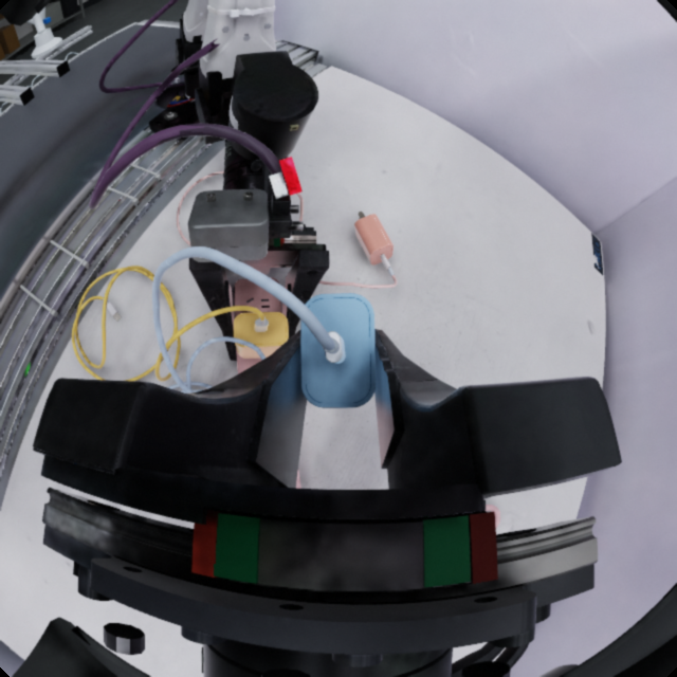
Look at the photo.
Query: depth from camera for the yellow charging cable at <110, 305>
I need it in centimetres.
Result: Approximately 27.5 cm.
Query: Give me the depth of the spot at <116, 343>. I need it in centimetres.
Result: Approximately 27.6 cm.
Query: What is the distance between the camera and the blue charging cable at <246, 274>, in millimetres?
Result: Approximately 83 mm.
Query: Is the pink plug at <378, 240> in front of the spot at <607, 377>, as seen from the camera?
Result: Yes.
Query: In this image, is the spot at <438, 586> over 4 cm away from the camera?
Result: No.
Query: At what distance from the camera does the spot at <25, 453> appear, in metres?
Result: Approximately 0.214 m.
